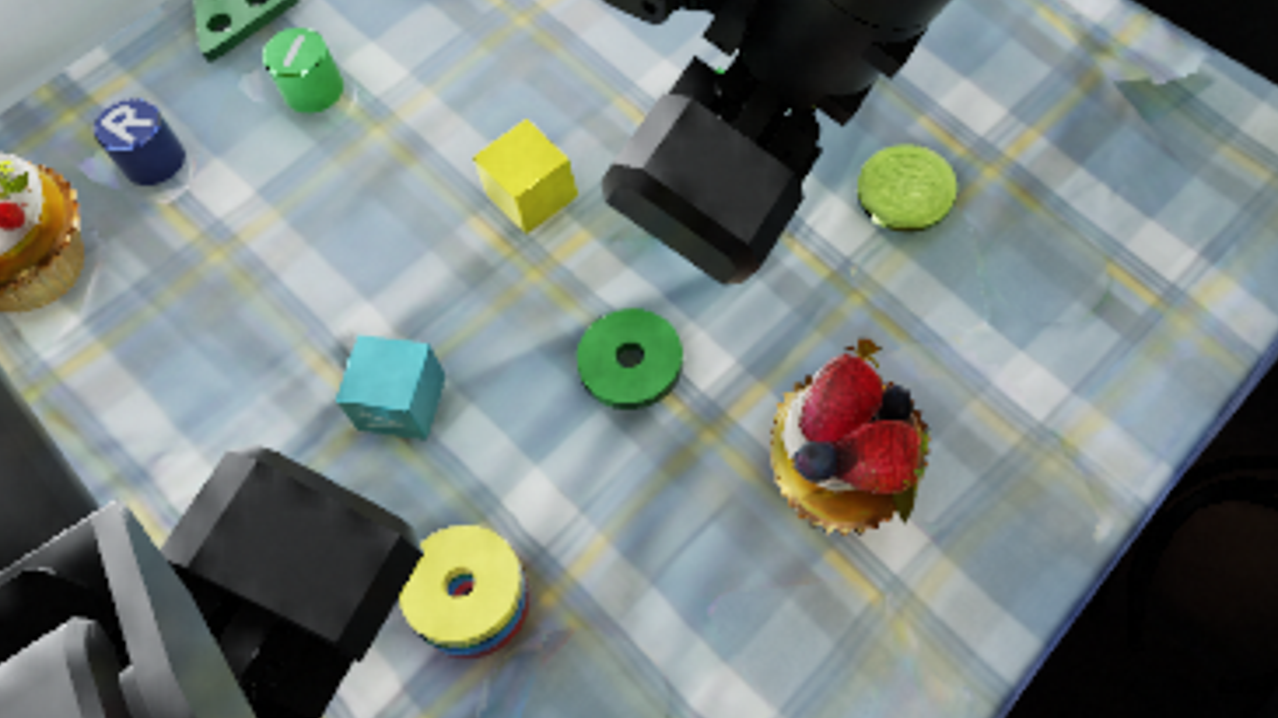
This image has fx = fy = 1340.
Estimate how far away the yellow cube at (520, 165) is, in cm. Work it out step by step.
Real size ≈ 4.1 cm
Edge pixels: (498, 136), (555, 213)
Size in the image = √((555 − 498)² + (213 − 136)²) = 96 px
Distance = focal length × real size / size in the image = 1340 × 4.1 / 96 = 57.2 cm
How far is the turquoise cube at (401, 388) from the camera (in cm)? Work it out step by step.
Real size ≈ 3.9 cm
Edge pixels: (343, 377), (440, 396)
Size in the image = √((440 − 343)² + (396 − 377)²) = 99 px
Distance = focal length × real size / size in the image = 1340 × 3.9 / 99 = 52.8 cm
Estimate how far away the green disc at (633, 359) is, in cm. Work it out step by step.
Real size ≈ 4.3 cm
Edge pixels: (578, 359), (682, 359)
Size in the image = 682 − 578 = 104 px
Distance = focal length × real size / size in the image = 1340 × 4.3 / 104 = 55.4 cm
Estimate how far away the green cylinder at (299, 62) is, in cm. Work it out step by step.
Real size ≈ 3.9 cm
Edge pixels: (284, 31), (324, 111)
Size in the image = √((324 − 284)² + (111 − 31)²) = 89 px
Distance = focal length × real size / size in the image = 1340 × 3.9 / 89 = 58.7 cm
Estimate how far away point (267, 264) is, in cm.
58.5
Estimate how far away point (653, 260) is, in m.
0.59
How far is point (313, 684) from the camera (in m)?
0.39
